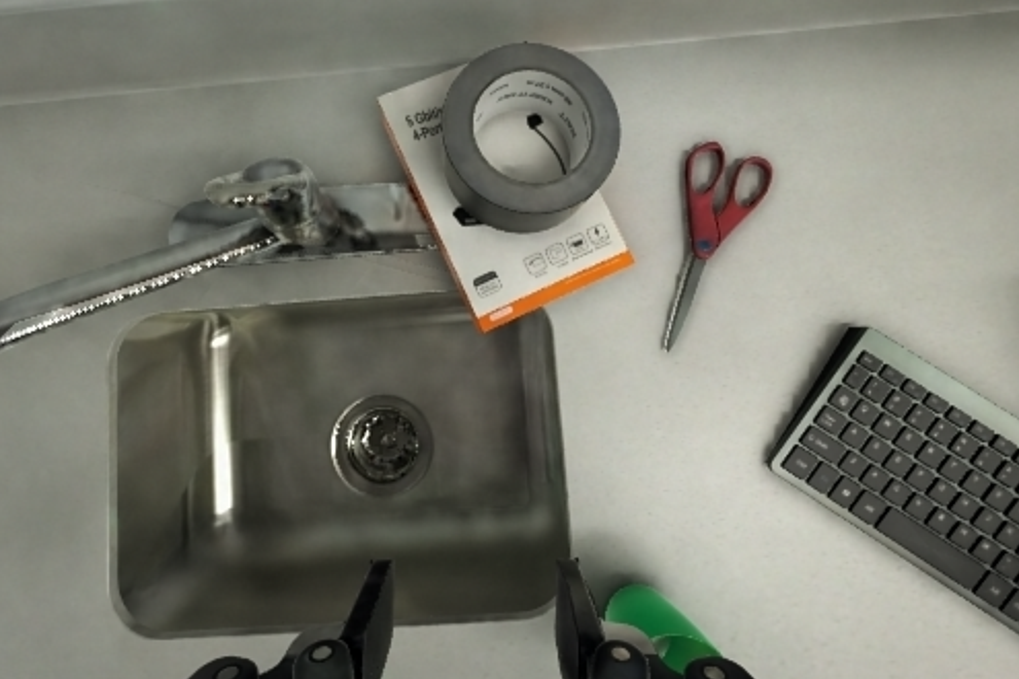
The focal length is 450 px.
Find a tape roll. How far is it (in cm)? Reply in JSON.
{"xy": [595, 122], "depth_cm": 29.6}
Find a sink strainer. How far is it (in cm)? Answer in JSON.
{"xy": [377, 443], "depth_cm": 55.5}
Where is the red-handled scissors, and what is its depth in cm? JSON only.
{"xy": [698, 221], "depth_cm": 37.1}
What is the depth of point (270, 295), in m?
0.39
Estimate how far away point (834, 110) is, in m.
0.38
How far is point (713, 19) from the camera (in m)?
0.37
